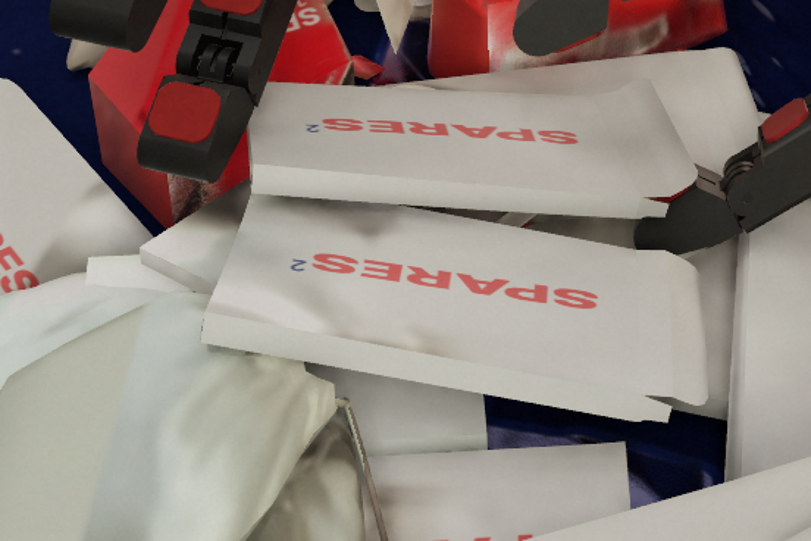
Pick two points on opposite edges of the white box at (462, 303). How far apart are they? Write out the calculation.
Physical size ≈ 22.9 cm
Edges: (226, 263), (704, 345)
Size in pixels = sqrt((704 - 226)^2 + (345 - 263)^2) = 485 px
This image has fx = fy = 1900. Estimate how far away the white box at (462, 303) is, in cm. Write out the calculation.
Depth = focal length * physical size / size in pixels = 1900 * 22.9 / 485 = 89.7 cm
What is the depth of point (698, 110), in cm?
111.6
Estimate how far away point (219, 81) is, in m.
0.975
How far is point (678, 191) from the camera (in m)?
0.981
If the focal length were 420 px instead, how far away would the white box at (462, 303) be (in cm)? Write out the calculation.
Depth = focal length * physical size / size in pixels = 420 * 22.9 / 485 = 19.8 cm
